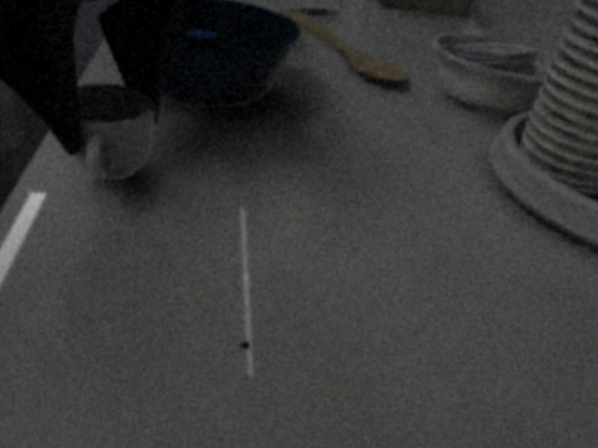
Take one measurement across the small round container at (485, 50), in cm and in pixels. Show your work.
Real size: about 9.8 cm
Edges: (454, 50), (535, 50)
Size in pixels = 535 - 454 = 81 px
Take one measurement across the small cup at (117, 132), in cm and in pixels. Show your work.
Real size: about 4.4 cm
Edges: (81, 128), (152, 136)
Size in pixels = sqrt((152 - 81)^2 + (136 - 128)^2) = 71 px
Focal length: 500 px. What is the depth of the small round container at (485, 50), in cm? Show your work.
Distance = focal length * real size / size in pixels = 500 * 9.8 / 81 = 60.5 cm
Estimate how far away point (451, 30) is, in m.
0.85
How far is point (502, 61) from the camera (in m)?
0.54
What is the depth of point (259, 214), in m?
0.34
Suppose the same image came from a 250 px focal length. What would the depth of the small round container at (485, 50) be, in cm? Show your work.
Distance = focal length * real size / size in pixels = 250 * 9.8 / 81 = 30.2 cm
